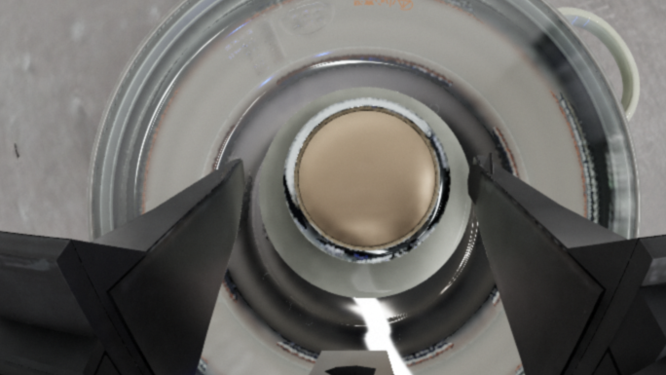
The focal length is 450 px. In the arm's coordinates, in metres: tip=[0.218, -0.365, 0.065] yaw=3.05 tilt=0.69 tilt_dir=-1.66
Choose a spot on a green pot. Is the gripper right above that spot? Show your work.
Green pot: pixel (610, 35)
Where the gripper would land: (358, 178)
Error right in the image ≈ 0.129 m
Error up in the image ≈ 0.076 m
Image right, in the arm's axes = (cos(yaw), sin(yaw)) = (cos(3.05), sin(3.05)) = (-0.996, 0.091)
Image up, in the arm's axes = (-sin(yaw), cos(yaw)) = (-0.091, -0.996)
Move = error right * image right + error up * image up = 0.129 * (-0.996, 0.091) + 0.076 * (-0.091, -0.996) = (-0.135, -0.064) m
Target = tip + move = (0.218, -0.365) + (-0.135, -0.064) = (0.083, -0.429) m
Length of the move = sqrt((-0.135)^2 + (-0.064)^2) = 0.149 m
Lined up (within 0.02 m)? 0.149 >= 0.02, so no
